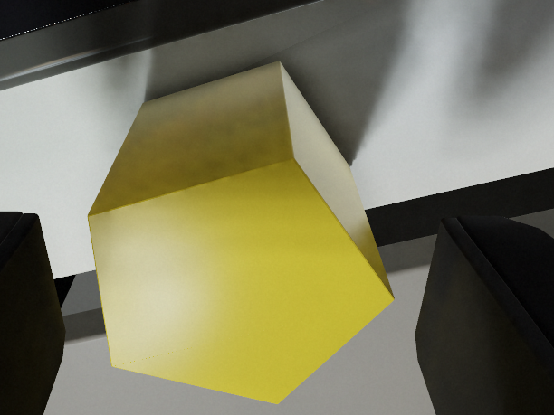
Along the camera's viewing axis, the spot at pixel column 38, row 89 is 9.6 cm out.
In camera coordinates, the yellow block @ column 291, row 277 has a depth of 7.0 cm.
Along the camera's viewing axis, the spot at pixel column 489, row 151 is 10.6 cm out.
